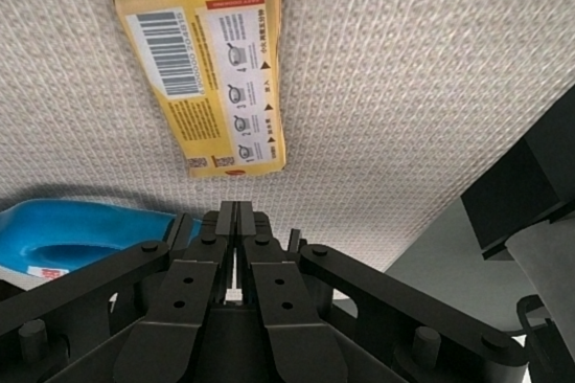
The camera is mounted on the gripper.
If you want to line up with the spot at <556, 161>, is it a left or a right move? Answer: Right
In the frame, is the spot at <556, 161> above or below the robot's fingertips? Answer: Above
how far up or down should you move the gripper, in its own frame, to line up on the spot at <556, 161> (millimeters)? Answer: Down by 31 mm
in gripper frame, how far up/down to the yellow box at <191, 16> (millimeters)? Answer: Up by 91 mm
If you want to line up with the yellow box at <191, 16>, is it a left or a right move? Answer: Left
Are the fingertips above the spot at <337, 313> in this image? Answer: Yes
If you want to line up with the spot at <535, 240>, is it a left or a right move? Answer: Right
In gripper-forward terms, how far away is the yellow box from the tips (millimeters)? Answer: 35 mm
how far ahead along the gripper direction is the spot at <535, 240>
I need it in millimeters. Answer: 213 mm
